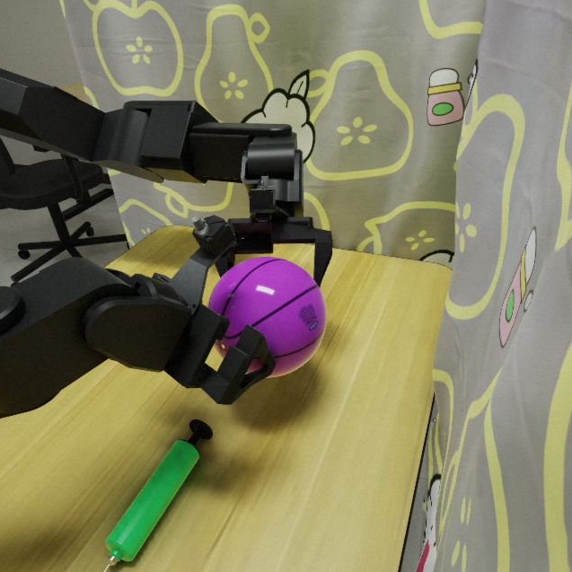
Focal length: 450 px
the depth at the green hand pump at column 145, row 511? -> ~41.3 centimetres
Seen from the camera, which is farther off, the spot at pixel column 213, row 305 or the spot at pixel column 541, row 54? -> the spot at pixel column 213, row 305
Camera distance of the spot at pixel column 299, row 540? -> ~41.1 centimetres
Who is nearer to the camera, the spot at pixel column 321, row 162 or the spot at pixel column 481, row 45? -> the spot at pixel column 481, row 45
